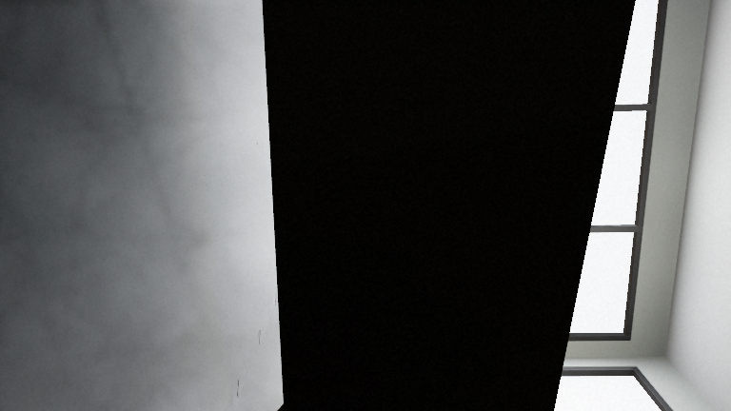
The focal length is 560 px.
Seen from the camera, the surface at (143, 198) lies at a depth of 38.5 centimeters.
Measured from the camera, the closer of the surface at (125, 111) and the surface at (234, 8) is the surface at (125, 111).
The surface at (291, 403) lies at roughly 3.3 centimeters from the camera.
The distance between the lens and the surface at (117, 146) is 34.8 centimeters.
